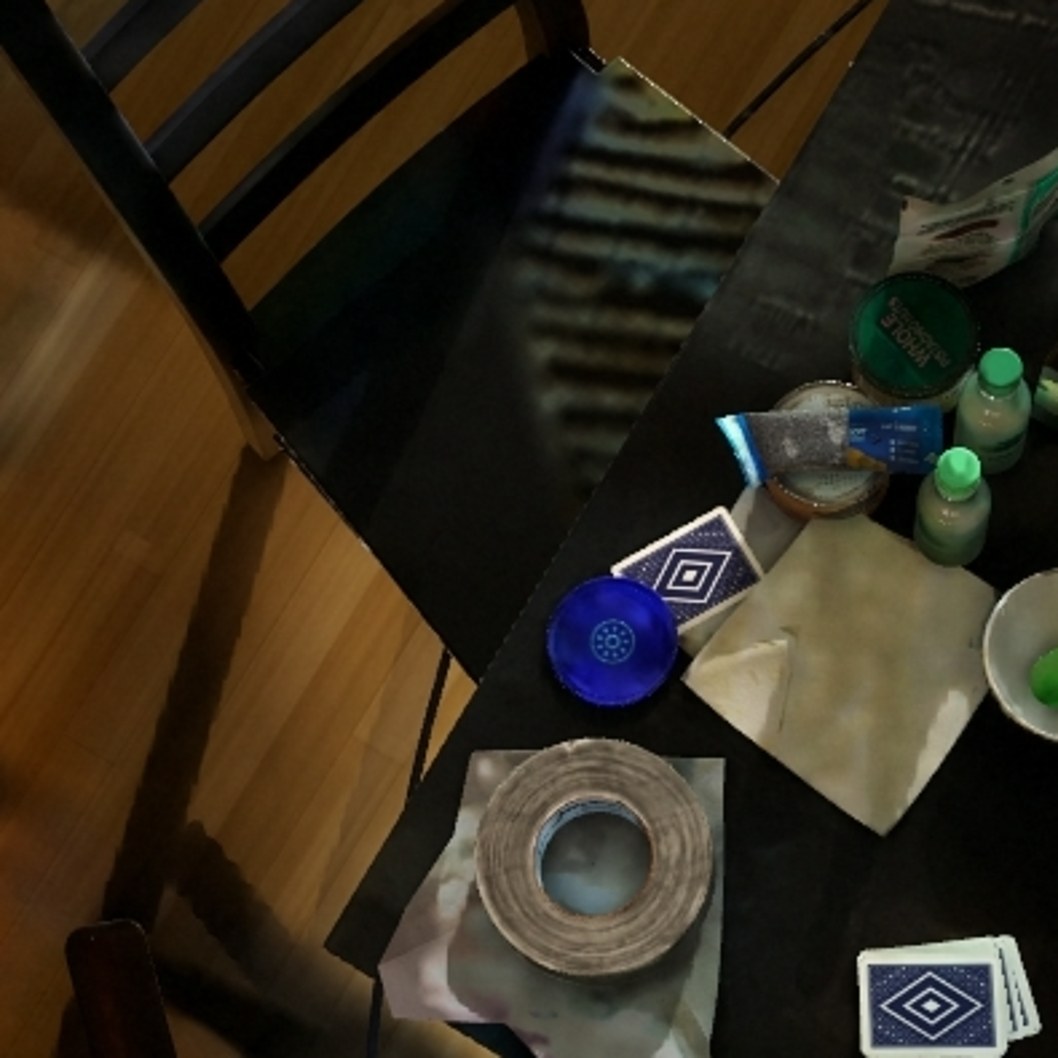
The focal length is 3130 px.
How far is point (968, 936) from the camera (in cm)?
201.6
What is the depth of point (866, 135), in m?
2.189
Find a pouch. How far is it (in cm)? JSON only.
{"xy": [946, 237], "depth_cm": 202.5}
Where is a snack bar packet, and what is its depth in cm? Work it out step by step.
Location: (842, 448)
Edges: (733, 450), (942, 439)
Span in pixels = sqrt((942 - 733)^2 + (450 - 439)^2) = 209 px
Real span: about 13.7 cm
Depth = focal length * real span / span in pixels = 3130 * 13.7 / 209 = 205.2 cm
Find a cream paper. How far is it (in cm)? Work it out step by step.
Location: (887, 657)
Edges: (761, 746), (902, 536)
Span in pixels = sqrt((902 - 761)^2 + (746 - 536)^2) = 253 px
Real span: about 16.9 cm
Depth = focal length * real span / span in pixels = 3130 * 16.9 / 253 = 209.1 cm
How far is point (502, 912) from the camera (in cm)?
200.8
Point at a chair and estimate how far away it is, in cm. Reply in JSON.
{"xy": [454, 301], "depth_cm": 249.6}
